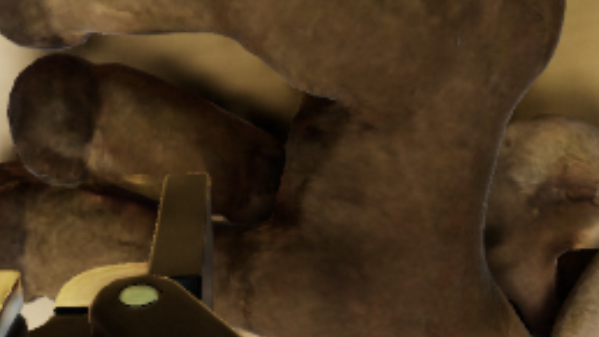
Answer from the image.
**Question:** camera to pixel (x=337, y=80) distance pls
**Answer:** 8.0 inches.

**Question:** camera to pixel (x=91, y=175) distance pls
**Answer:** 9.2 inches.

**Question:** camera to pixel (x=237, y=277) distance pls
**Answer:** 8.7 inches.

**Question:** camera to pixel (x=35, y=70) distance pls
**Answer:** 8.9 inches.

**Question:** camera to pixel (x=330, y=75) distance pls
**Answer:** 7.9 inches.

